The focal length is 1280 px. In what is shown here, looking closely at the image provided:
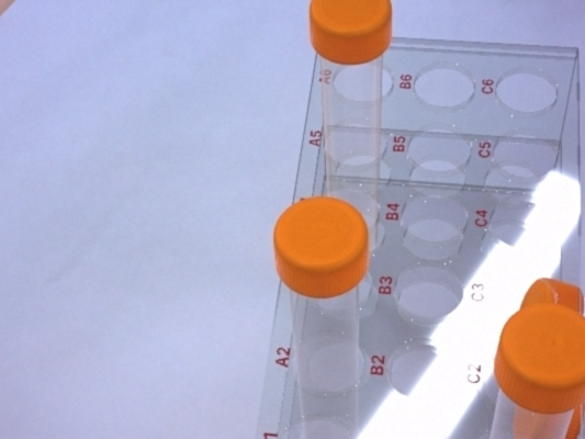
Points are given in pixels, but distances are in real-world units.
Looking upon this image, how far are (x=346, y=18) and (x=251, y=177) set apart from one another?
0.456 feet

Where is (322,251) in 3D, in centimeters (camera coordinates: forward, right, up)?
(27.5, 0.6, -0.7)

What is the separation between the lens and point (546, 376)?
0.834 feet

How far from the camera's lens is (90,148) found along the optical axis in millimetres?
459

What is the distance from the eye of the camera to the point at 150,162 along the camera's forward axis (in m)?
0.455

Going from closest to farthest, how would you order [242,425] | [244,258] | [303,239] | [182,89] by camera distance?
[303,239] < [242,425] < [244,258] < [182,89]

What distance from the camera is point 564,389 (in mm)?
254

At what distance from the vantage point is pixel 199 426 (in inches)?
15.43

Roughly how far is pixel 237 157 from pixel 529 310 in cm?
20.7

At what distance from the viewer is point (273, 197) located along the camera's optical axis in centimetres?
44.4

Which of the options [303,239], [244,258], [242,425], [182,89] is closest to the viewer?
[303,239]

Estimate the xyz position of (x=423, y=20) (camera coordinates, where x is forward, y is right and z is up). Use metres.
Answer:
(0.492, 0.050, 0.076)

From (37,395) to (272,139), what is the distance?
12.5cm

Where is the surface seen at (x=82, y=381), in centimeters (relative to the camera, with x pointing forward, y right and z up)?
(40.3, -6.6, -5.1)

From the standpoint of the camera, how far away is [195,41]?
489mm

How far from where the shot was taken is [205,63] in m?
0.482

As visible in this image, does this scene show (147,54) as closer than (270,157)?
No

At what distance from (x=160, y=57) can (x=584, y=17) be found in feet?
0.531

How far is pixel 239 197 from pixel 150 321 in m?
0.057

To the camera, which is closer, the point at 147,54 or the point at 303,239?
the point at 303,239

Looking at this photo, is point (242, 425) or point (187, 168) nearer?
point (242, 425)

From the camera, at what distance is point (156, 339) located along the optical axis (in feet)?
1.348

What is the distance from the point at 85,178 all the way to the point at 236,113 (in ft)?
0.197
